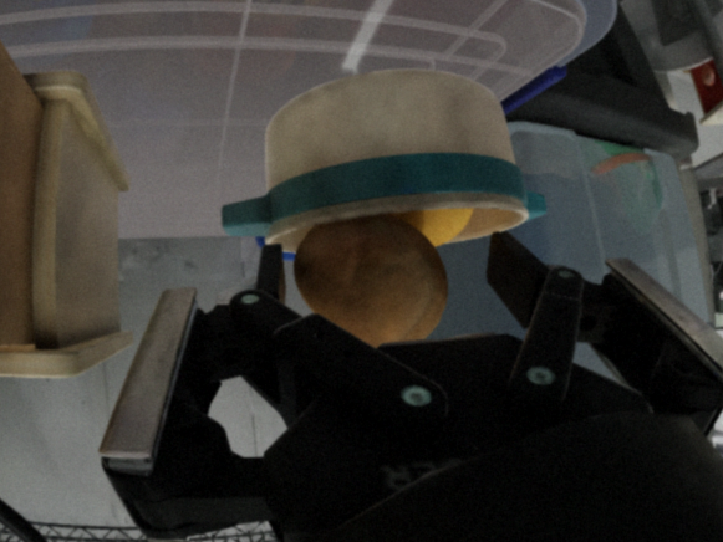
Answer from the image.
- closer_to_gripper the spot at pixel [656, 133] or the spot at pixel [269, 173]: the spot at pixel [269, 173]
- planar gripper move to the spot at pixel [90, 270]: left 13 cm, down 1 cm
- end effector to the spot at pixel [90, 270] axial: 1 cm
